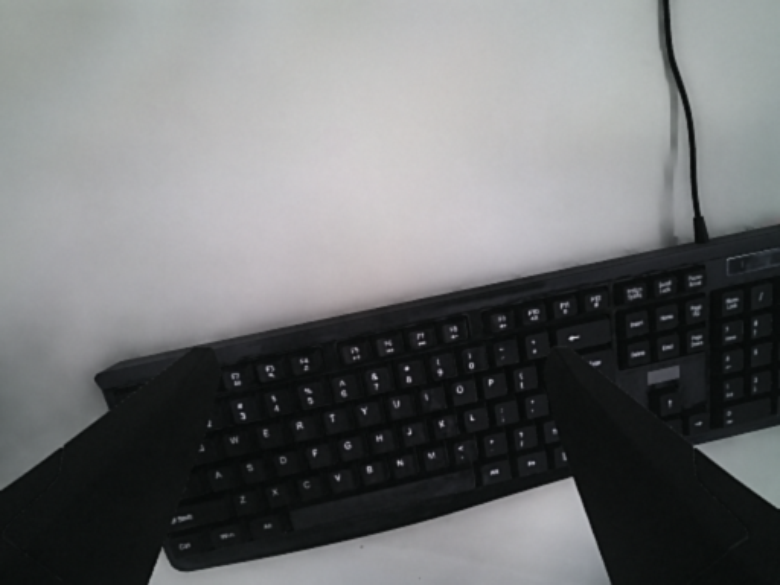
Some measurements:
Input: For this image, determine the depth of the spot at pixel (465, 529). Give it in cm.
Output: 27.1cm
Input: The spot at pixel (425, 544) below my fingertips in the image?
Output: Yes
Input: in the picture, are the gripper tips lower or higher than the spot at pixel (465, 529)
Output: Higher
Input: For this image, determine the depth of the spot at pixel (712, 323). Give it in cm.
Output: 24.2cm
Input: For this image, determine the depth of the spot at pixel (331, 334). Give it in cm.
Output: 21.7cm
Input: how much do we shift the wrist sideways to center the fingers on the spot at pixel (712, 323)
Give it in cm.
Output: Right 20.3cm
